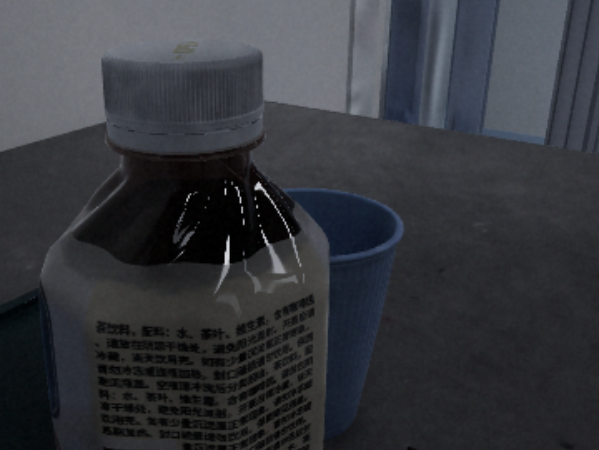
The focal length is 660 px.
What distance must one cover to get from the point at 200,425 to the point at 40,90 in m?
0.741

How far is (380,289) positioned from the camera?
0.970 ft

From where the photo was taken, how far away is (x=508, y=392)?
37.2 cm

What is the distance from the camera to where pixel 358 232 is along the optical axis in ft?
1.107

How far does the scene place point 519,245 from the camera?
0.548m

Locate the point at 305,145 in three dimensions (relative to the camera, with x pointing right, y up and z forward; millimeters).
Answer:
(6, 94, 787)

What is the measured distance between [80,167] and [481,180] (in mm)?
420

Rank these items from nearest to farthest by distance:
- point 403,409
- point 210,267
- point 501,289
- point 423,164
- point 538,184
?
point 210,267
point 403,409
point 501,289
point 538,184
point 423,164

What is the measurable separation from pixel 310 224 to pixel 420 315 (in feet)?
1.041

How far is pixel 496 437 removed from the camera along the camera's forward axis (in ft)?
1.110

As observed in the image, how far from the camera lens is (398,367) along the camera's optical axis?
15.27 inches

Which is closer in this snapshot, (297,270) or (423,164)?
(297,270)

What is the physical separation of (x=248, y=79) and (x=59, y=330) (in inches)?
2.35

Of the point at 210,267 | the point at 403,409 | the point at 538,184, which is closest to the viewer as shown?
the point at 210,267

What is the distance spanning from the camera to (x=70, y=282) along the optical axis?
0.386ft

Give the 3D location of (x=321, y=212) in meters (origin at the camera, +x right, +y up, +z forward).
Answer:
(0.011, 0.006, 0.344)

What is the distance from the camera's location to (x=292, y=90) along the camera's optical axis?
1.254m

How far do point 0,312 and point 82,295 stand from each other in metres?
0.329

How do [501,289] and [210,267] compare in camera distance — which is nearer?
[210,267]

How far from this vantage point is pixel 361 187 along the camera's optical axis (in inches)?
26.04

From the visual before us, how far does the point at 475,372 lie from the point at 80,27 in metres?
0.647

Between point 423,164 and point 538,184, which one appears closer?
point 538,184

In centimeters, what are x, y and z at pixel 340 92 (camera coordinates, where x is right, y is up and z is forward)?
(8.4, 28.0, 141.8)
